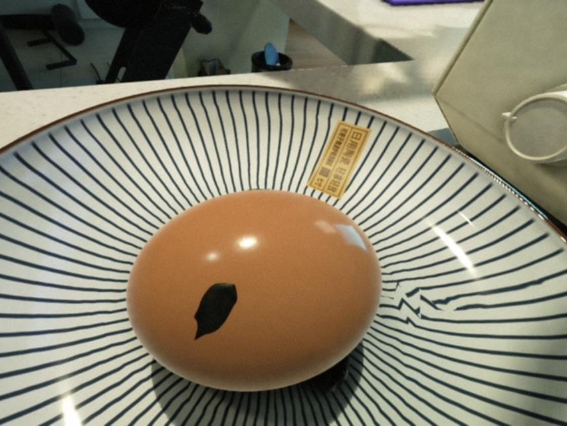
<question>Please compute the straight-line distance between pixel (x=21, y=229) and the brown egg at (x=275, y=319). Answer in a sentence.</question>
<answer>The distance from pixel (x=21, y=229) to the brown egg at (x=275, y=319) is 3.3 inches.</answer>
<question>Tell me the distance from the camera to the brown egg at (x=275, y=319). Answer in a sentence.</question>
<answer>Seen from the camera, the brown egg at (x=275, y=319) lies at a depth of 2.0 inches.</answer>
<question>How far is pixel (x=246, y=191) located from pixel (x=62, y=86)? Answer in a sentence.</question>
<answer>The segment joining pixel (x=246, y=191) and pixel (x=62, y=86) has a length of 84.7 inches.</answer>
<question>Pixel (x=62, y=86) and pixel (x=383, y=221): which is further from the camera? Answer in a sentence.</question>
<answer>In terms of distance to the camera, between pixel (x=62, y=86) and pixel (x=383, y=221) the larger belongs to pixel (x=62, y=86).</answer>
<question>If I drew a straight line from pixel (x=441, y=144) to pixel (x=105, y=399), how long would it be? Answer in a sentence.</question>
<answer>Taking depth into account, pixel (x=441, y=144) and pixel (x=105, y=399) are 5.4 inches apart.</answer>
